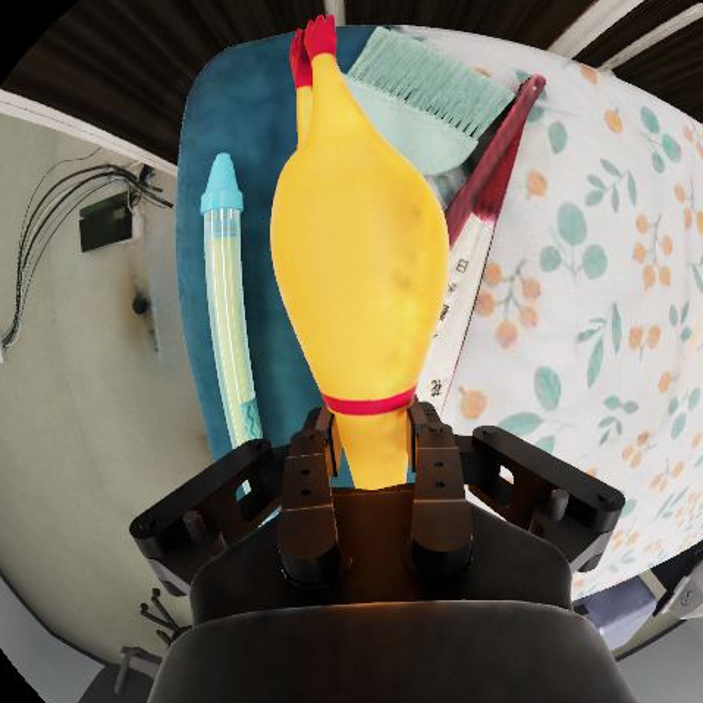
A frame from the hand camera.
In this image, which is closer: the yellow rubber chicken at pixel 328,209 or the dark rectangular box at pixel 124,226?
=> the yellow rubber chicken
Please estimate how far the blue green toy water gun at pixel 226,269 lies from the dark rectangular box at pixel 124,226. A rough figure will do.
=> about 103 cm
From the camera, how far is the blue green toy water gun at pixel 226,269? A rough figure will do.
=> about 21 cm
